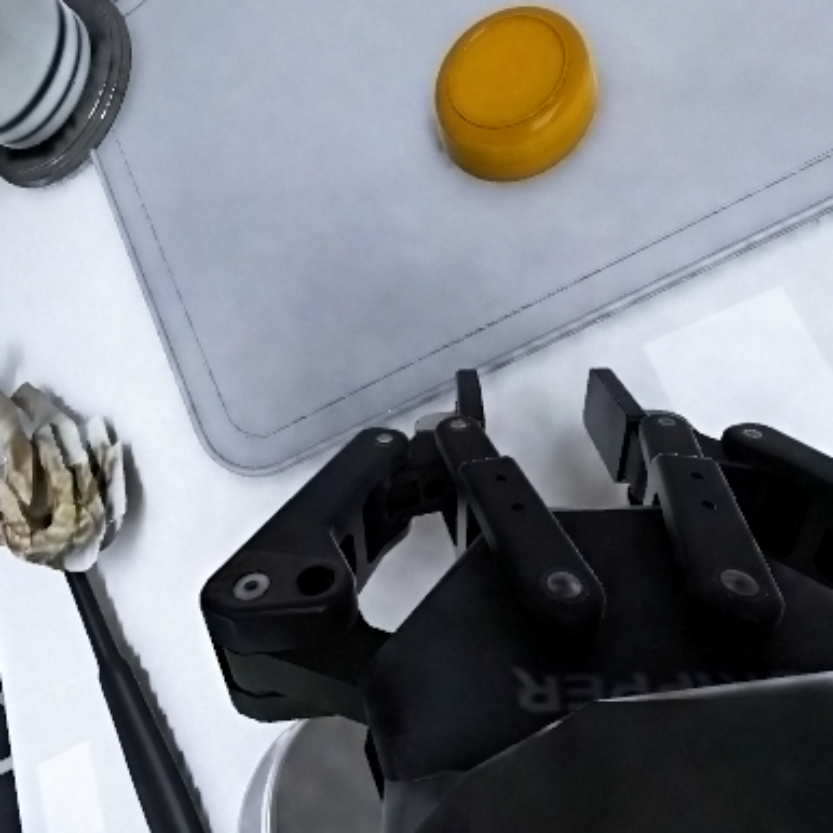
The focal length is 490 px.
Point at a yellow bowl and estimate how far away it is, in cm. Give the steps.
Position in the image: (538, 61)
Endpoints: (494, 13), (535, 175)
Span in the image = sqrt((535 - 494)**2 + (175 - 13)**2) = 167 px
Actual span ~ 7.4 cm
Depth = focal length * actual span / span in the image = 490 * 7.4 / 167 = 21.7 cm
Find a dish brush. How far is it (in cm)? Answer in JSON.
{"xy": [42, 506], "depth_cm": 26.3}
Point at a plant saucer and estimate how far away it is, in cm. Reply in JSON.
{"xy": [117, 67], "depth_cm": 31.9}
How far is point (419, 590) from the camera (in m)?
0.228
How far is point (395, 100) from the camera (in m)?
0.262
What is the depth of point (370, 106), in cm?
26.6
